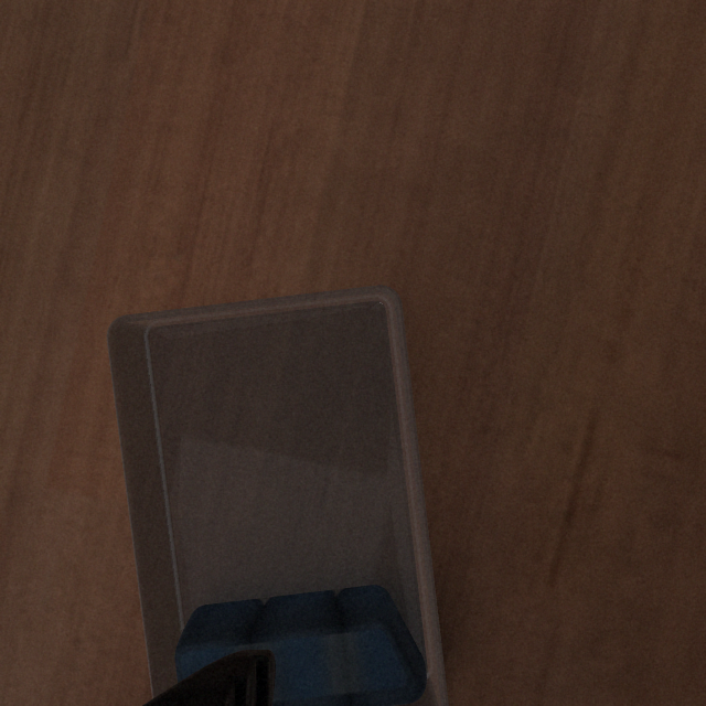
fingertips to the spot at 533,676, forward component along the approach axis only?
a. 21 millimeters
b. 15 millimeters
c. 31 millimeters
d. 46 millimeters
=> d. 46 millimeters
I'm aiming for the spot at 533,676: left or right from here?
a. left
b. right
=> b. right
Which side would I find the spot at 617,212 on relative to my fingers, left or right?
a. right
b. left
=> a. right
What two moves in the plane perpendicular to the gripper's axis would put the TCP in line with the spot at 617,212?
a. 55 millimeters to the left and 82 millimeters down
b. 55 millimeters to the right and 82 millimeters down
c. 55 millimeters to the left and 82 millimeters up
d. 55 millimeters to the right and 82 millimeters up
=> d. 55 millimeters to the right and 82 millimeters up
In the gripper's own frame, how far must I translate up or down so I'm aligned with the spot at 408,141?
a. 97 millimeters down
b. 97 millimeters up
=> b. 97 millimeters up
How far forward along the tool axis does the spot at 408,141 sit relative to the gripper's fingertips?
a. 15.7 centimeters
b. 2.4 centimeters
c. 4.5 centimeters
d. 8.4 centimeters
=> c. 4.5 centimeters
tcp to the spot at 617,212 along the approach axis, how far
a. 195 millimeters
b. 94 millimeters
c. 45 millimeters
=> c. 45 millimeters
